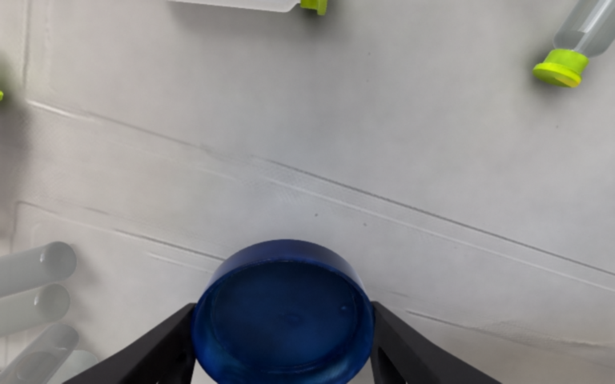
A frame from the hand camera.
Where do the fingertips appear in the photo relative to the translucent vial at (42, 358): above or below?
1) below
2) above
2
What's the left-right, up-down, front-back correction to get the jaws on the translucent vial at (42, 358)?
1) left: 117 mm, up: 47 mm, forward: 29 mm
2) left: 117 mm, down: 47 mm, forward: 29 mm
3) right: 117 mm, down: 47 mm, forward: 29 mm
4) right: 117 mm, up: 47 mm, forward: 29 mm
2
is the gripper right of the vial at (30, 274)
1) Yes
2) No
1
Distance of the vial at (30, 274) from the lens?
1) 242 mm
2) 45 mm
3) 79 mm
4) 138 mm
4
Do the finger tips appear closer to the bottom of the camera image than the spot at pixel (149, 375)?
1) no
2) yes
1
